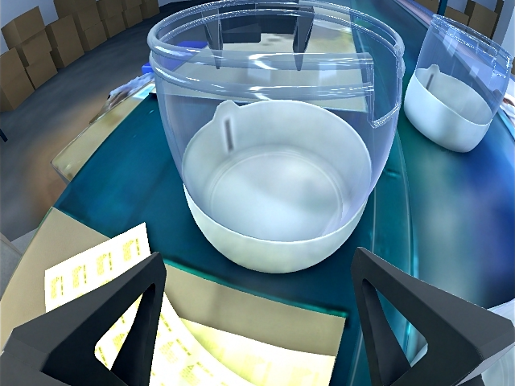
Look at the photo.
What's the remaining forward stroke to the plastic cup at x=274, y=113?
1.1 centimetres
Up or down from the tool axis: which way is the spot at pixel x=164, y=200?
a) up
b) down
b
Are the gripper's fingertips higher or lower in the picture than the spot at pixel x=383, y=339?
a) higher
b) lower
a
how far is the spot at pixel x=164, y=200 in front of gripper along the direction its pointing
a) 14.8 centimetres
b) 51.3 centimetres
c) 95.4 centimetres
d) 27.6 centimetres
a
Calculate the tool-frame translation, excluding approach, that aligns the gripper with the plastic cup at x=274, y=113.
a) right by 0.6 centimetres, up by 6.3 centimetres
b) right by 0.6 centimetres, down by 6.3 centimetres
a
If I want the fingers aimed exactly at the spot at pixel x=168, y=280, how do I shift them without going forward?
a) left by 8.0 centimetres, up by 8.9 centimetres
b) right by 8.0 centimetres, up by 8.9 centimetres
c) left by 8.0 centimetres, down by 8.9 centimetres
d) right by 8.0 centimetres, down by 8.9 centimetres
c
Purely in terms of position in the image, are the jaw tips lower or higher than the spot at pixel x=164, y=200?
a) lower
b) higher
a
